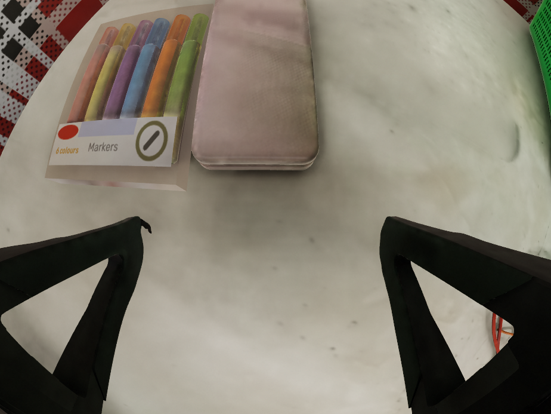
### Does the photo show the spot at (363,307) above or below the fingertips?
below

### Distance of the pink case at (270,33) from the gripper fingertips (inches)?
5.1

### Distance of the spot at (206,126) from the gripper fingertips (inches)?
2.8

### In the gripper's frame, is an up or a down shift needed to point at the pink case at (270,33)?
up

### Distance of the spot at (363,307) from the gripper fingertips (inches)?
3.6

